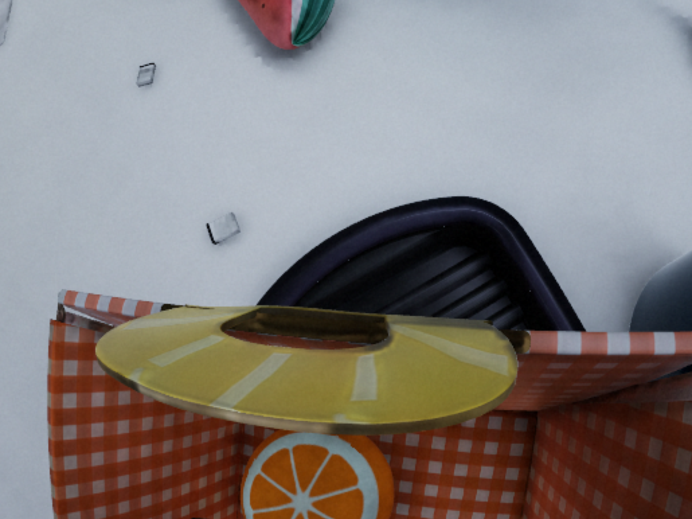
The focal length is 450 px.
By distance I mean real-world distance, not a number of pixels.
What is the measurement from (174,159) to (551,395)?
0.255m

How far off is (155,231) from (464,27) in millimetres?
248

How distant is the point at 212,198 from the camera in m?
0.261

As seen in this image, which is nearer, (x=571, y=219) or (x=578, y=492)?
(x=578, y=492)

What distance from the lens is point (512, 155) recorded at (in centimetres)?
24.7

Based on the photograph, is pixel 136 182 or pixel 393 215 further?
pixel 136 182

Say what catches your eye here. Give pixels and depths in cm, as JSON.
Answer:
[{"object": "small block", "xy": [215, 227], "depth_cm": 25.0}]

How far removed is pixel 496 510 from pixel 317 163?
0.671ft

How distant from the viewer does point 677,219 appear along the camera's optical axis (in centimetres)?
22.4

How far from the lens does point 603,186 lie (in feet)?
0.772

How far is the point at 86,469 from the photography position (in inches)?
4.69

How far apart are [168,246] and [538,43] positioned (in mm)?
280

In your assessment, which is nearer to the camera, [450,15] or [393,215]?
[393,215]

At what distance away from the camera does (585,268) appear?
22.5cm

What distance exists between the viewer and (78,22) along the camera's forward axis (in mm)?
334

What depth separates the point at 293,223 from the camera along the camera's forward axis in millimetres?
251

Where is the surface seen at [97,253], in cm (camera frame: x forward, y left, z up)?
(26.2, 16.3, 0.4)

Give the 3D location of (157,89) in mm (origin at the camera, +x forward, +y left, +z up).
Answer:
(292, 138, 125)
